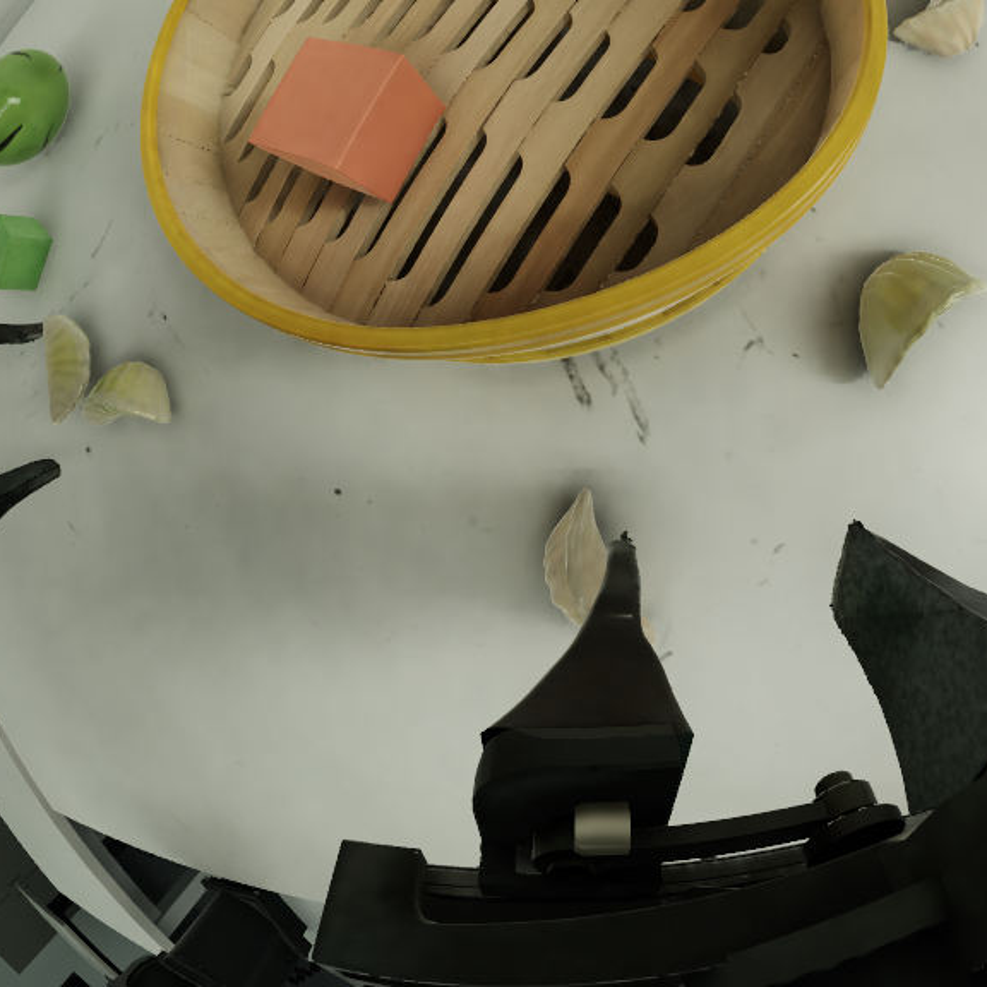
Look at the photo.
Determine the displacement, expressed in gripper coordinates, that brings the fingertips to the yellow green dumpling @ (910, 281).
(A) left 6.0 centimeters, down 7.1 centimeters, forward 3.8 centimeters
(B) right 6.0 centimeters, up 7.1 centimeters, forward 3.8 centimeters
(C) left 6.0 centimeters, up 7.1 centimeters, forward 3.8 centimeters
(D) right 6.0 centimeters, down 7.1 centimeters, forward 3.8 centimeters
B
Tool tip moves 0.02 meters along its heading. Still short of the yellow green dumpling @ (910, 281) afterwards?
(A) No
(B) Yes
B
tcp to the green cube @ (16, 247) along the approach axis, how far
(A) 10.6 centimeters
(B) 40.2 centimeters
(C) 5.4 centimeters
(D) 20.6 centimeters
A
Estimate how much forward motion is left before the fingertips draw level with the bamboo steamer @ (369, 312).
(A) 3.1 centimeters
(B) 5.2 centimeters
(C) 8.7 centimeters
B
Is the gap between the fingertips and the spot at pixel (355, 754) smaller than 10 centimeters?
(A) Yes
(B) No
B
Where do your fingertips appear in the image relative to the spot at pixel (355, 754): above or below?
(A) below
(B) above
B
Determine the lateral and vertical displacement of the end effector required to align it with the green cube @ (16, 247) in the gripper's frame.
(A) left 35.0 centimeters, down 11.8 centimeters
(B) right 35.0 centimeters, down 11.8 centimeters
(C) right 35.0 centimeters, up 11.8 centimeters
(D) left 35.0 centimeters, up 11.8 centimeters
D
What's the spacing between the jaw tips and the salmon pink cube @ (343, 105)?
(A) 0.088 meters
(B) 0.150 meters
B
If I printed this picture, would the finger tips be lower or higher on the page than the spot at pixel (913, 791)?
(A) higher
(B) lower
A
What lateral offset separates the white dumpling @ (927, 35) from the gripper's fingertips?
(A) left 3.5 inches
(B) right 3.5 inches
B
